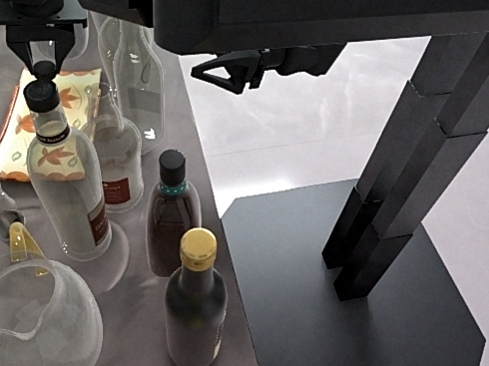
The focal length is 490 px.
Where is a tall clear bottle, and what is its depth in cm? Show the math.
Location: (78, 224)
Edge pixels: (37, 192), (100, 171)
Span in the image = √((100 − 37)² + (192 − 171)²) = 66 px
Actual span ≈ 7.4 cm
Depth = focal length × actual span / span in the image = 490 × 7.4 / 66 = 54.9 cm
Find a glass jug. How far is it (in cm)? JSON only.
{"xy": [55, 346], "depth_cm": 48.2}
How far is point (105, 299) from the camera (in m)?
0.64
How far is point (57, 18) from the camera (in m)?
0.53
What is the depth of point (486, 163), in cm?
195.4
